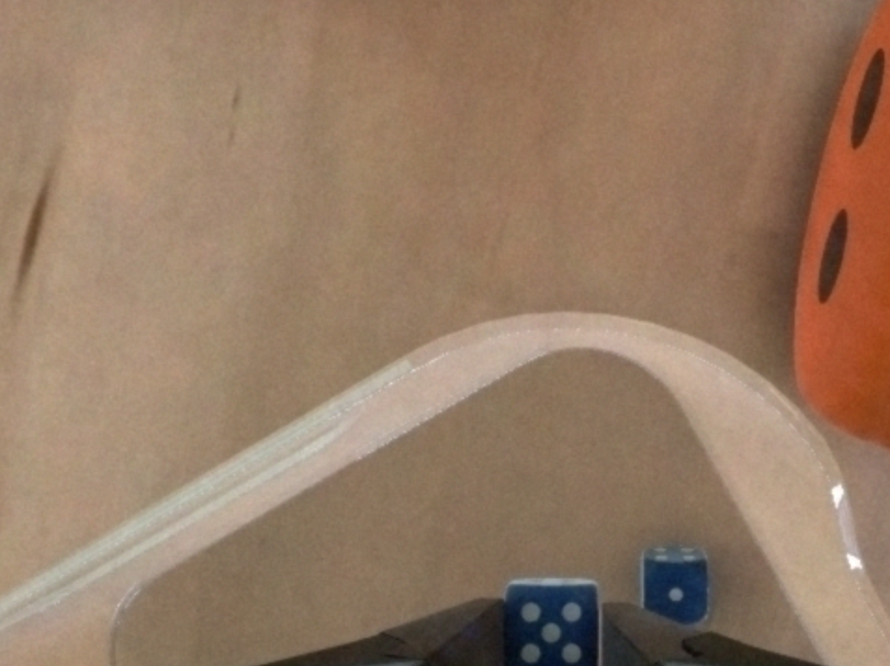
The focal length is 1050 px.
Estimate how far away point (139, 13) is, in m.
0.22
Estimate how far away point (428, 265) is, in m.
0.23
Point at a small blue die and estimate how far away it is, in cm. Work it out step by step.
Position in the image: (560, 624)
Edges: (503, 629), (598, 629)
Span in pixels = 598 − 503 = 95 px
Actual span ≈ 1.4 cm
Depth = focal length × actual span ÷ span in pixels = 1050 × 1.4 ÷ 95 = 15.5 cm
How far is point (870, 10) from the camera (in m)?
0.21
